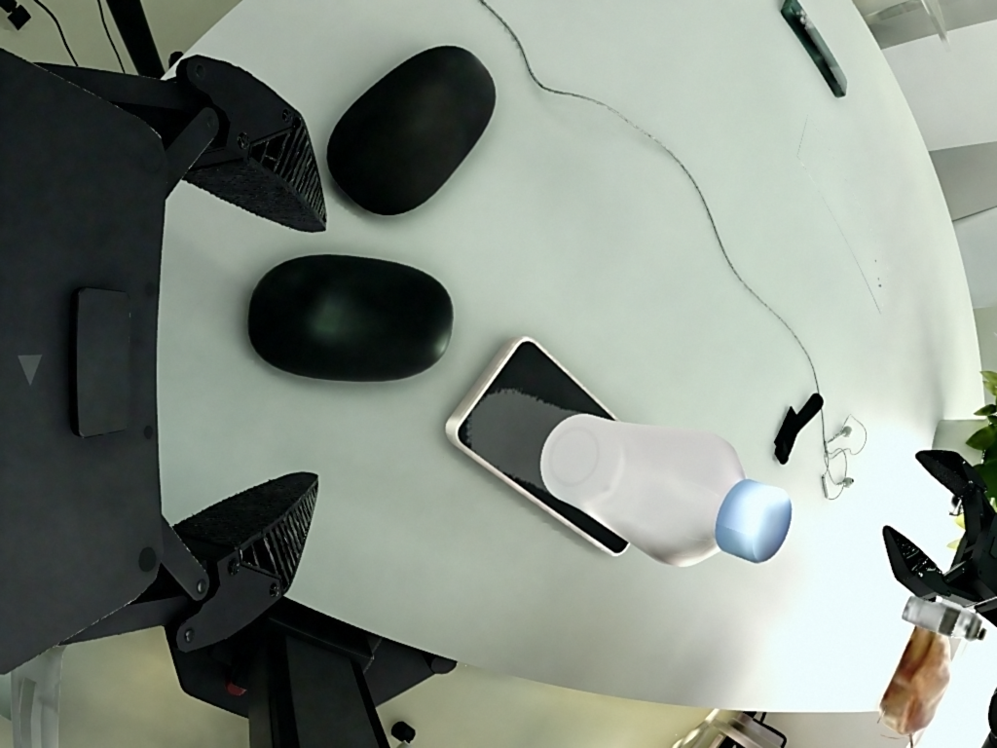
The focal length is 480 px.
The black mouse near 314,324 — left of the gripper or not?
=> Yes.
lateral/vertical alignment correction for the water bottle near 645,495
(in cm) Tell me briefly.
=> 13.3 centimetres right and 6.0 centimetres down, then it's aligned.
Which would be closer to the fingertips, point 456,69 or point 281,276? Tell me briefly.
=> Closer one's point 281,276.
